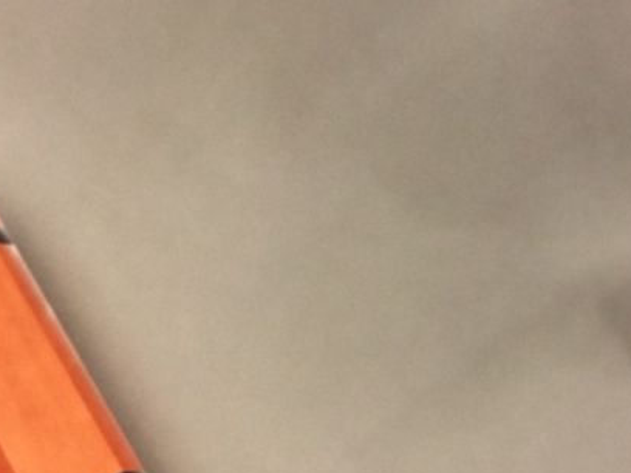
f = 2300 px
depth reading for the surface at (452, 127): 33 centimetres
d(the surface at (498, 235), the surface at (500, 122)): 2 centimetres
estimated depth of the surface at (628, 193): 33 centimetres
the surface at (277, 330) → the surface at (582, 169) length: 5 centimetres
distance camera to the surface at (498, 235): 33 centimetres
